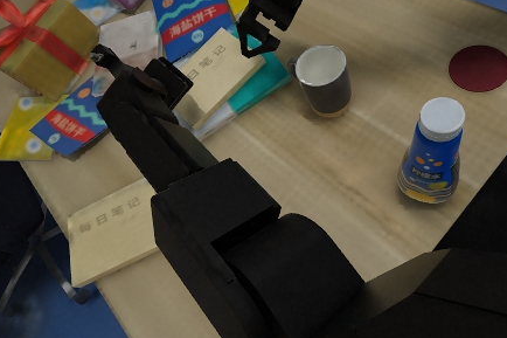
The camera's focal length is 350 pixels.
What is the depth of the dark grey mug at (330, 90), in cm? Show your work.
True span ≈ 12.5 cm
Edge pixels: (309, 48), (342, 113)
Span in the image = √((342 − 309)² + (113 − 48)²) = 73 px
Distance = focal length × true span ÷ span in the image = 350 × 12.5 ÷ 73 = 59.9 cm
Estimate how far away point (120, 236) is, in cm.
62.5
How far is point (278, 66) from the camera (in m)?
0.673
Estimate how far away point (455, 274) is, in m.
0.175
